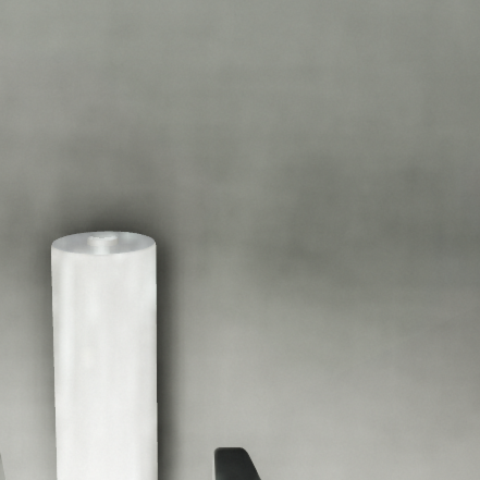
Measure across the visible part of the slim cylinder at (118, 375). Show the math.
True size ≈ 1.4 cm
Edges: (54, 377), (156, 375)
Apparent size = √((156 − 54)² + (377 − 375)²) = 102 px
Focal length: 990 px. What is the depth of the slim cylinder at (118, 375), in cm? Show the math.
Depth = focal length × true size ÷ apparent size = 990 × 1.4 ÷ 102 = 13.6 cm
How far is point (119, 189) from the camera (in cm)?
14.5
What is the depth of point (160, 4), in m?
0.14
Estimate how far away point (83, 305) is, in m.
0.13
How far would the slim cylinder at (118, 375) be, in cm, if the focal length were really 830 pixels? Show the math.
Depth = focal length × true size ÷ apparent size = 830 × 1.4 ÷ 102 = 11.4 cm
